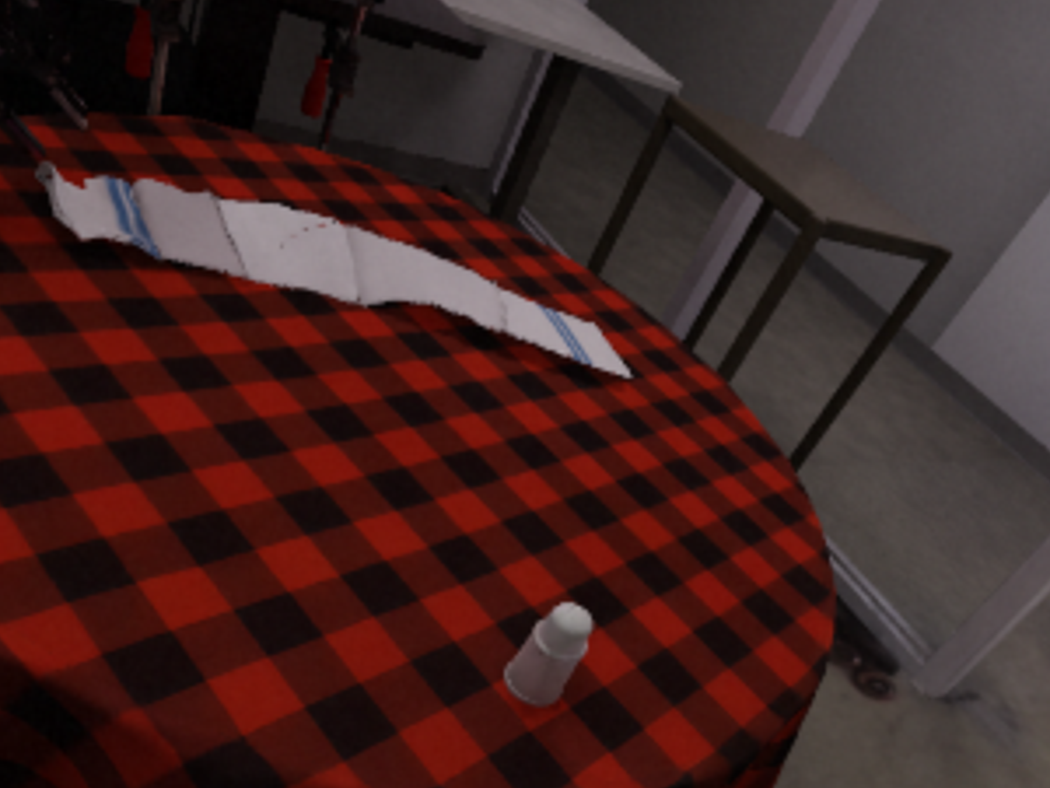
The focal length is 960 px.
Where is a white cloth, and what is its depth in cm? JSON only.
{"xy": [166, 218], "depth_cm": 86.9}
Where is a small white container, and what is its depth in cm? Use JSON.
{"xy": [568, 635], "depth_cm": 59.8}
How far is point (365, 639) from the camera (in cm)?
61.5
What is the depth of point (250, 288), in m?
0.866
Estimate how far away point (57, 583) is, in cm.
54.6
